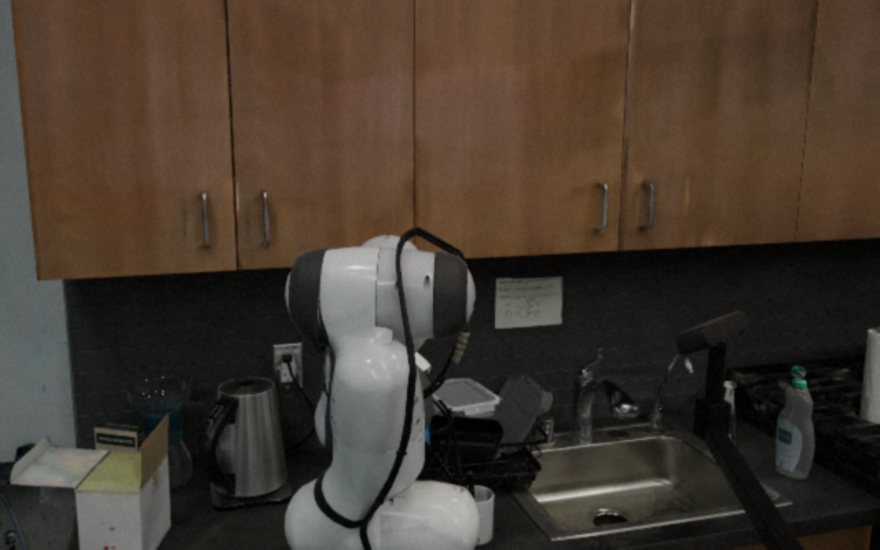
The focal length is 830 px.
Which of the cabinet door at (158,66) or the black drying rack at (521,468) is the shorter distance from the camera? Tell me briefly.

The cabinet door.

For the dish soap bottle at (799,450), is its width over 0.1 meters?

Nope.

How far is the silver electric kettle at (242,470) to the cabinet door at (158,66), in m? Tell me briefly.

Approximately 0.80 meters.

